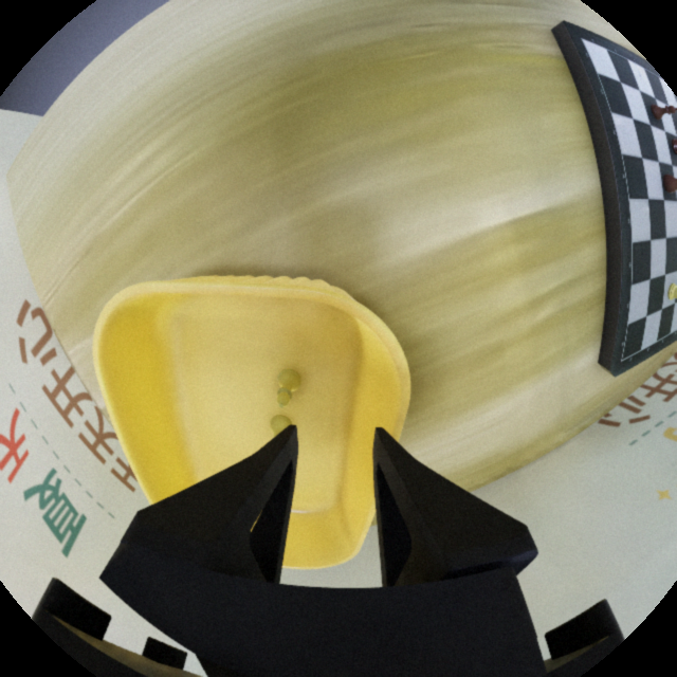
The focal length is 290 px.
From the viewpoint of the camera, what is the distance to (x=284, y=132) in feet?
0.453

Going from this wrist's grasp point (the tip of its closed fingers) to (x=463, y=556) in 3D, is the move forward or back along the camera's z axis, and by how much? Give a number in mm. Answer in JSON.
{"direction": "back", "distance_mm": 79}

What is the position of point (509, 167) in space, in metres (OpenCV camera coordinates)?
(0.113, -0.113, 0.142)

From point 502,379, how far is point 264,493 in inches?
7.90

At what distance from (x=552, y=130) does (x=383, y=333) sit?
204 millimetres

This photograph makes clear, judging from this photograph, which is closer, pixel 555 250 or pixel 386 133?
pixel 386 133

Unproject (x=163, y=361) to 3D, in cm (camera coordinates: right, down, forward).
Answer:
(-12.5, 1.6, 17.8)

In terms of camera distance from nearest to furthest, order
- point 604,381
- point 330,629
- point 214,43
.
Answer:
point 330,629 → point 214,43 → point 604,381

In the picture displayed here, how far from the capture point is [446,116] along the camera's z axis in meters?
0.132

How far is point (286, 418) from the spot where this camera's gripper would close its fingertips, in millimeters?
101

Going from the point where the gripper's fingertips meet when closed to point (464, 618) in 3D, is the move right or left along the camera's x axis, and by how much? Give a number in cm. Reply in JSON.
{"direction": "right", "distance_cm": 1.9}

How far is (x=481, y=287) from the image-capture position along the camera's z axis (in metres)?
0.173

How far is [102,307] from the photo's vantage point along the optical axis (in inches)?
6.94

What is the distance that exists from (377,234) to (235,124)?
0.377 feet

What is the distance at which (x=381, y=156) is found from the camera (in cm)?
14.4

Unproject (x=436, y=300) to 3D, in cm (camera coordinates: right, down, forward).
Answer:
(6.3, -2.4, 17.7)

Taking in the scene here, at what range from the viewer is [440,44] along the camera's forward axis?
10.9cm

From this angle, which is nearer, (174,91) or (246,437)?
(174,91)

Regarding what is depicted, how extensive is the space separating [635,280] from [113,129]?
433mm

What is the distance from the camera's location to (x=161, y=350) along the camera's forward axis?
0.174m

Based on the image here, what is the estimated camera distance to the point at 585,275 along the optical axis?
0.167 metres

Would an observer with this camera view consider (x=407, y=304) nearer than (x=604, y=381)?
Yes

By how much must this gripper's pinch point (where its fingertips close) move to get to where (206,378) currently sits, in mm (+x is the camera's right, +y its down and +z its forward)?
(-96, -11, 83)

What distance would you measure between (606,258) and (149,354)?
1.179 feet

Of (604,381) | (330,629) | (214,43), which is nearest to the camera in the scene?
(330,629)

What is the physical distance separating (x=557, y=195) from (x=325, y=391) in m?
0.225

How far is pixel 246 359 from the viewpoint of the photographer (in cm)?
18.9
